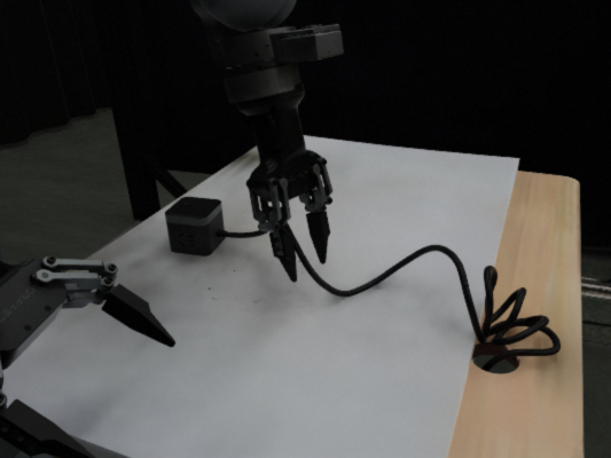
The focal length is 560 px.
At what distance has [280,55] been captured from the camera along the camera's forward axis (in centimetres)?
51.2

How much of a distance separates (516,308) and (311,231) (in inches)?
9.12

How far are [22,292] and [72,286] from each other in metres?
0.054

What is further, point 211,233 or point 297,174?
point 211,233

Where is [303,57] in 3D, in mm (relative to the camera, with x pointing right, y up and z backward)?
(-2, 152, -495)

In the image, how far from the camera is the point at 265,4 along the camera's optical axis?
50.5 cm

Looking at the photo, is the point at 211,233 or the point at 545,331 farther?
the point at 211,233

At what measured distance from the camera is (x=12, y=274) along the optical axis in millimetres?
375

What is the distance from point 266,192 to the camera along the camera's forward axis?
55.6cm

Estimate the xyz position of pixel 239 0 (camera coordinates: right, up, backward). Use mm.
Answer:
(-59, 203, -497)

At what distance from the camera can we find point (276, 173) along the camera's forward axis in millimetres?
557

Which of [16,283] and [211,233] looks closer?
[16,283]

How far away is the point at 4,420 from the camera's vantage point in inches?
12.47

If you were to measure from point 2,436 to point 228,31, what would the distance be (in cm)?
41.4

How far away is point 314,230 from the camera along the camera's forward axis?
24.55 inches

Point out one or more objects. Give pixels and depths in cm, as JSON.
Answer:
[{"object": "black cube power strip", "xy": [194, 218], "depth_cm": 71.3}, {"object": "black power cord", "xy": [405, 262], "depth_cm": 64.5}]

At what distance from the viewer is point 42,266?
0.388 meters

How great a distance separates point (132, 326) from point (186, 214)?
311 millimetres
